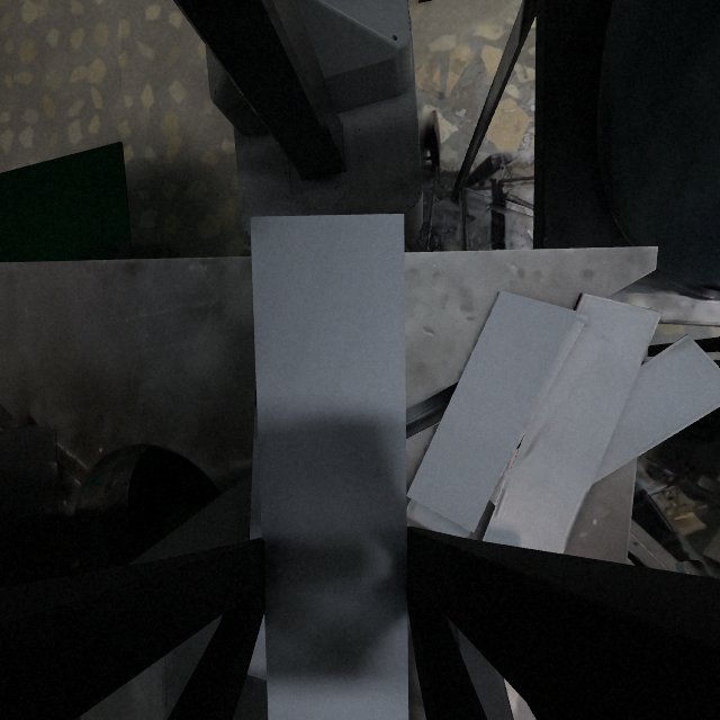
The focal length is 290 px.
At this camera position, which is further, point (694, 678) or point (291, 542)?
point (291, 542)

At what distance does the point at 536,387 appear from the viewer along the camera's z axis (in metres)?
0.211

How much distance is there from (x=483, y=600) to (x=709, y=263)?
1.326ft

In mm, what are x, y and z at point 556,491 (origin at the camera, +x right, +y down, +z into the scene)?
(143, 95, 213)

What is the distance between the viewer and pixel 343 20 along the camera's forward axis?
0.570 m

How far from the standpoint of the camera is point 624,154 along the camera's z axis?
0.874 ft

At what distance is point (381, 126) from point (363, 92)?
7.8cm

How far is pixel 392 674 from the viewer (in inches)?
2.93

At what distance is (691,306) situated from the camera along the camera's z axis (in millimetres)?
322

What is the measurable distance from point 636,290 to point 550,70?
272 millimetres

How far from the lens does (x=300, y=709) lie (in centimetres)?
7.5

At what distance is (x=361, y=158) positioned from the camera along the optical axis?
0.747 meters

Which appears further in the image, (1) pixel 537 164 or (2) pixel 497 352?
(1) pixel 537 164

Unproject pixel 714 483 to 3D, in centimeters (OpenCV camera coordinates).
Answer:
(83.5, 29.0, 69.0)

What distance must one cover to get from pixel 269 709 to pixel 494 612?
87mm

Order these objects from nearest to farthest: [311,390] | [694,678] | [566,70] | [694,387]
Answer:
[694,678]
[311,390]
[694,387]
[566,70]

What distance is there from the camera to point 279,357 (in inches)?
2.77
